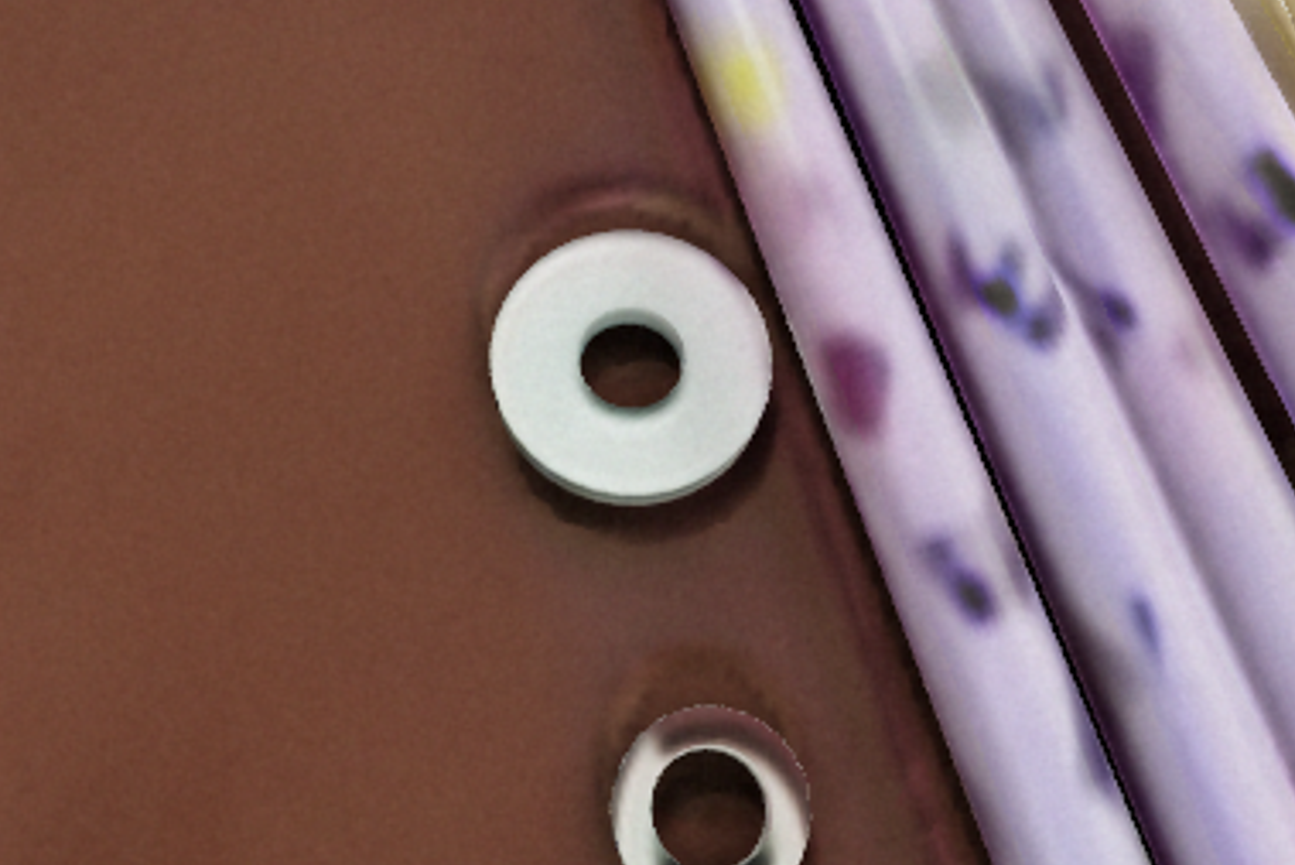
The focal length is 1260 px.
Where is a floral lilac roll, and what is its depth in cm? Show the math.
Pixel: (780, 131)
Endpoints: (816, 398), (935, 348)
Span in pixels = sqrt((935 - 816)^2 + (398 - 348)^2) = 129 px
True span ≈ 2.9 cm
Depth = focal length * true span / span in pixels = 1260 * 2.9 / 129 = 28.3 cm
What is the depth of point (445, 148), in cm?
32.4
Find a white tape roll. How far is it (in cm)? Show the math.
Pixel: (705, 415)
Endpoints: (489, 367), (771, 367)
Span in pixels = 771 - 489 = 282 px
True span ≈ 6.5 cm
Depth = focal length * true span / span in pixels = 1260 * 6.5 / 282 = 29.0 cm
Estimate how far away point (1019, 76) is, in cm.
30.2
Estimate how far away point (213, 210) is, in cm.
31.5
